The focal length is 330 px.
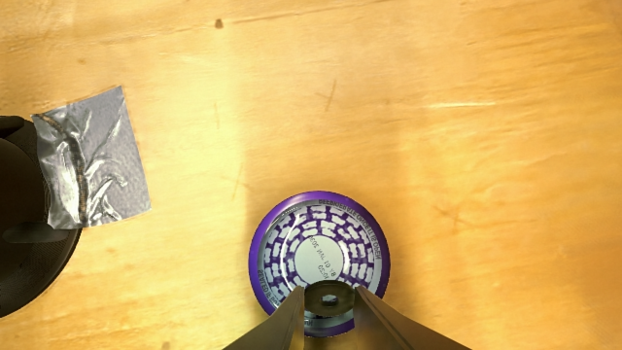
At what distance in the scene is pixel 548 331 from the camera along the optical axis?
15.7 centimetres

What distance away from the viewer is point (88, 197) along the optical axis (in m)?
0.168

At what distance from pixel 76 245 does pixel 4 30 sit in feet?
0.431

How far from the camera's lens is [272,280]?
6.30 inches

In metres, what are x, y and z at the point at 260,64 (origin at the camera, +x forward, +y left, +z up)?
(0.183, 0.028, 0.061)

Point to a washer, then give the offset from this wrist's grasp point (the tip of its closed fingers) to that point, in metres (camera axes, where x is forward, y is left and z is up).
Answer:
[324,308], offset (0.001, 0.001, -0.005)

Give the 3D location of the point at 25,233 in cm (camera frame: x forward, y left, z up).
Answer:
(14.6, 12.5, -2.6)

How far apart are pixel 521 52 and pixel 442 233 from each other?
0.111 meters

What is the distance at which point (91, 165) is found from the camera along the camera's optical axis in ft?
0.562

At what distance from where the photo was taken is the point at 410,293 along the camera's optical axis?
0.160 meters

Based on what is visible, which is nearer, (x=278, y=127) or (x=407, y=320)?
(x=407, y=320)

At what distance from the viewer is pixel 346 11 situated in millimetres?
190

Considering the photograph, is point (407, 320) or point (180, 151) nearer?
point (407, 320)

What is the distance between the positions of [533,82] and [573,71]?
2.4cm

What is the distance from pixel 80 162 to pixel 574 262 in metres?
0.253

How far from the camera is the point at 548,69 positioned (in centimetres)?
18.3

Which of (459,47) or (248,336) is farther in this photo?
(459,47)

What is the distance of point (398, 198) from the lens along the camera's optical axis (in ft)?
0.555
